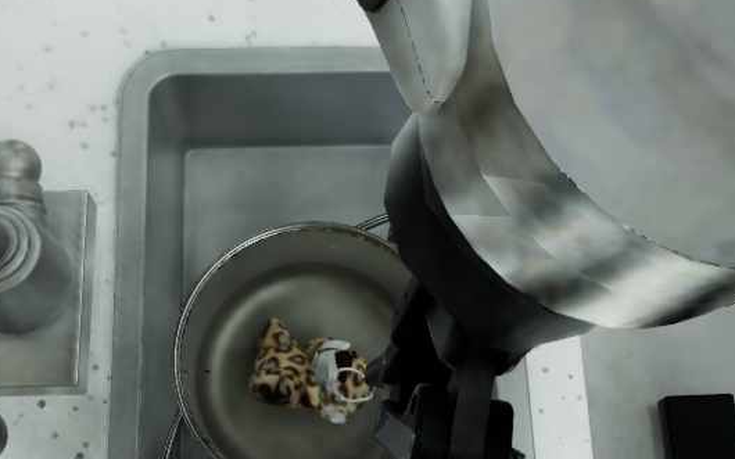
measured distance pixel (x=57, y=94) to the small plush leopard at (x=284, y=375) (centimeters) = 17.5
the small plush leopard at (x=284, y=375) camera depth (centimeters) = 50.6
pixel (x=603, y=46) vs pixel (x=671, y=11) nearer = pixel (x=671, y=11)
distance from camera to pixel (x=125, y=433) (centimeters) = 46.5
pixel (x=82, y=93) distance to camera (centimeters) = 52.1
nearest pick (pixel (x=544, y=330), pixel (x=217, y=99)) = pixel (x=544, y=330)
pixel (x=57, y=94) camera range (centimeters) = 52.0
